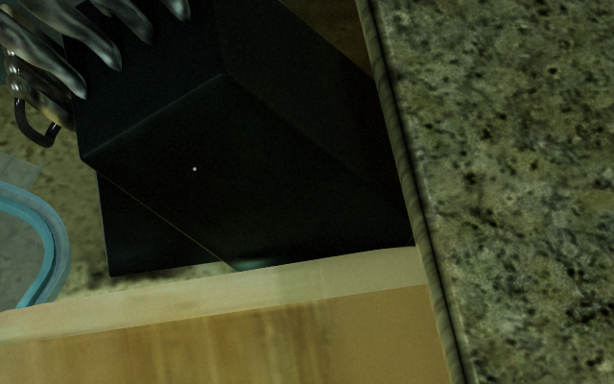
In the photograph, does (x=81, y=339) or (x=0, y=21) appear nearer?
(x=0, y=21)

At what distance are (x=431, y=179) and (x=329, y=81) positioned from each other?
0.113 m

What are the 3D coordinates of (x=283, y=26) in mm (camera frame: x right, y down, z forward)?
(-16, -110, 1569)

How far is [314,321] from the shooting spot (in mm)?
1568

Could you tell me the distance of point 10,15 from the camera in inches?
57.30

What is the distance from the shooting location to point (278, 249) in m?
1.591

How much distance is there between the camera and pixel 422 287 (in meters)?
1.583

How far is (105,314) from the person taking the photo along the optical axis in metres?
1.575

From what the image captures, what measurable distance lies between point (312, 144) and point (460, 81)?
0.127 meters

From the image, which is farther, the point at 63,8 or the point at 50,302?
the point at 50,302

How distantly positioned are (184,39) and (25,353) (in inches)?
9.54

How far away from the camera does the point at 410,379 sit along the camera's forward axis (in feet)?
5.041

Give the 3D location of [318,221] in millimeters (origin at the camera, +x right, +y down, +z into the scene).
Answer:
(7, 20, 1575)

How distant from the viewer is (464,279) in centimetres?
147.4

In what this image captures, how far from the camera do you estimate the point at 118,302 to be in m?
1.580

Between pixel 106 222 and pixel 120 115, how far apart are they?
0.110 meters
